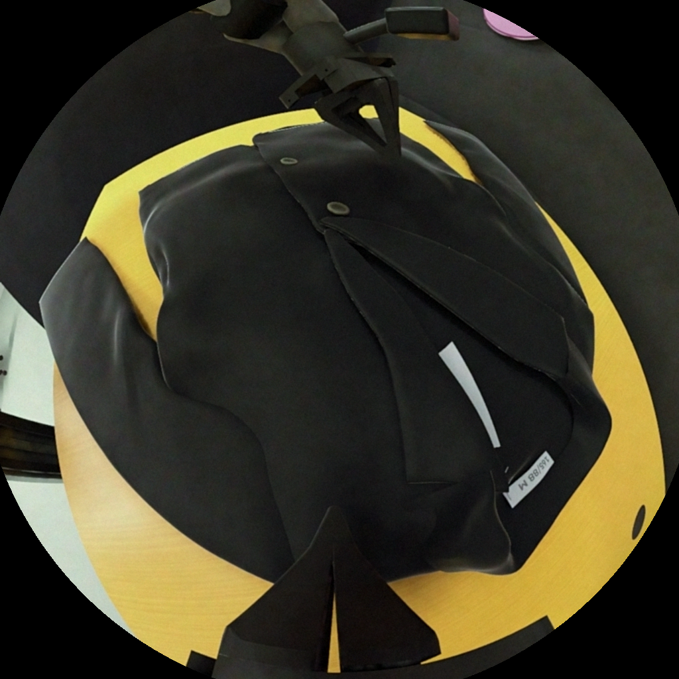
When the black long sleeved jacket at (341,315) and the surface at (245,176) are compared by distance to the camera, the closer is the black long sleeved jacket at (341,315).
In this image, the depth of the surface at (294,546) is roughly 12 centimetres.
When the surface at (520,331) and the surface at (538,237) are compared by camera distance, the farther is the surface at (538,237).
In this image, the depth of the surface at (563,468) is roughly 14 centimetres.
The scene depth at the surface at (482,246) is 21 centimetres.
